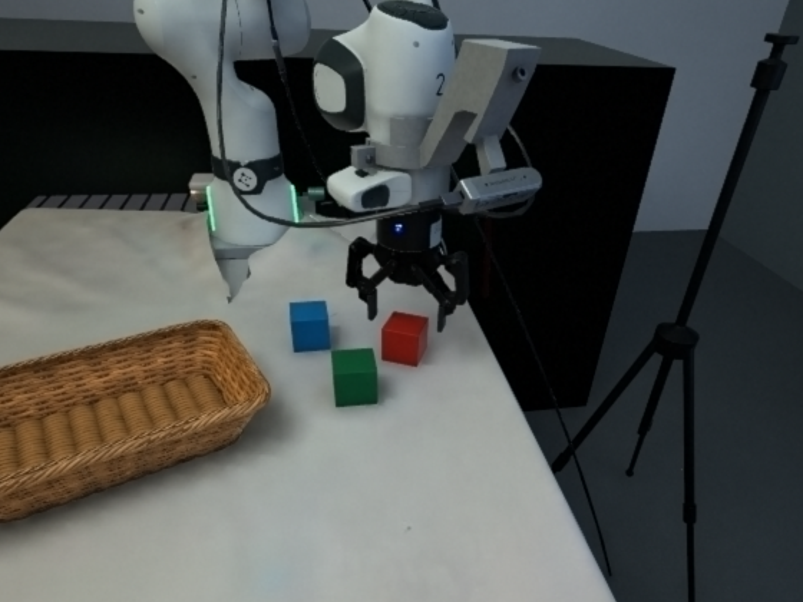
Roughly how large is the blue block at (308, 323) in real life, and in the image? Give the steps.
True size ≈ 6.8 cm
Edges: (307, 301), (311, 351)
Size in the image = sqrt((311 - 307)^2 + (351 - 301)^2) = 50 px
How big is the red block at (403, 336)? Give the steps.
True size ≈ 6.7 cm
Edges: (399, 363), (408, 314)
Size in the image = sqrt((408 - 399)^2 + (363 - 314)^2) = 50 px
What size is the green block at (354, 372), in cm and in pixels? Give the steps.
True size ≈ 6.6 cm
Edges: (353, 349), (356, 405)
Size in the image = sqrt((356 - 353)^2 + (405 - 349)^2) = 56 px
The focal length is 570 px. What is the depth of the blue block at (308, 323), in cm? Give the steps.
Distance = focal length * true size / size in the image = 570 * 6.8 / 50 = 77.5 cm
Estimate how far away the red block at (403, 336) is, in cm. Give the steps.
Distance = focal length * true size / size in the image = 570 * 6.7 / 50 = 76.4 cm
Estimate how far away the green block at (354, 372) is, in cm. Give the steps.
Distance = focal length * true size / size in the image = 570 * 6.6 / 56 = 67.2 cm
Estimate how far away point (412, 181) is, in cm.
58.6
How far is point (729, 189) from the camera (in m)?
0.92
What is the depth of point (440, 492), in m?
0.57
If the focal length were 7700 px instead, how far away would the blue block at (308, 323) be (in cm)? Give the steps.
Distance = focal length * true size / size in the image = 7700 * 6.8 / 50 = 1047.2 cm
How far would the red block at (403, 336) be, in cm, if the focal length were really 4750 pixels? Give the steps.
Distance = focal length * true size / size in the image = 4750 * 6.7 / 50 = 636.5 cm
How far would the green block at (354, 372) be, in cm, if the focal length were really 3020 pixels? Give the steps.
Distance = focal length * true size / size in the image = 3020 * 6.6 / 56 = 355.9 cm
